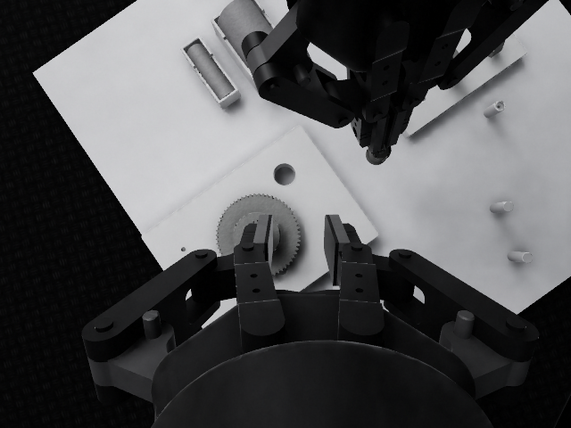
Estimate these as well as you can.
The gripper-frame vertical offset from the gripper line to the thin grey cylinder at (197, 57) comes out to 3.5 inches up.
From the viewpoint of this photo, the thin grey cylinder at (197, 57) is 11.3 inches away.
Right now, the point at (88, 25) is 10.7 inches from the gripper tips.
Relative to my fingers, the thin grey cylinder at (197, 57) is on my left.
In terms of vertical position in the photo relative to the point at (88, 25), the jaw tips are further down.
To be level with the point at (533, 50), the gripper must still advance 5.8 inches.
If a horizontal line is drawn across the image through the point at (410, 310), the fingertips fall above it.
